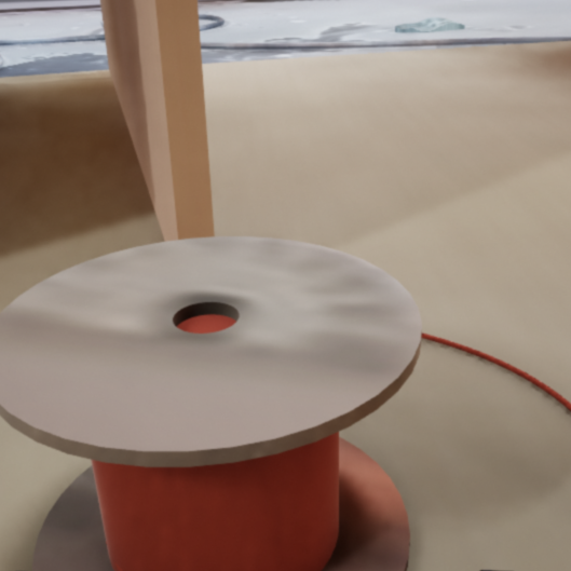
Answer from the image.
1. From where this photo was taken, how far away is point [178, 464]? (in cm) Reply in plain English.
The camera is separated from point [178, 464] by 15.7 cm.
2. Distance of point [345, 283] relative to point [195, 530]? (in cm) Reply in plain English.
The actual distance between point [195, 530] and point [345, 283] is close to 8.1 cm.
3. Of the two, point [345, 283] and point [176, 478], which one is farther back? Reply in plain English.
In this photo, of point [345, 283] and point [176, 478], the more distant one is point [345, 283].
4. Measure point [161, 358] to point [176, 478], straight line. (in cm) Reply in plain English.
The vector from point [161, 358] to point [176, 478] has a length of 3.0 cm.
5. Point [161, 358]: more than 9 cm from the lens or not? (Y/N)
Y.
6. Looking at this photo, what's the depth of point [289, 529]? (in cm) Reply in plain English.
Point [289, 529] appears at a camera distance of 20.2 cm.
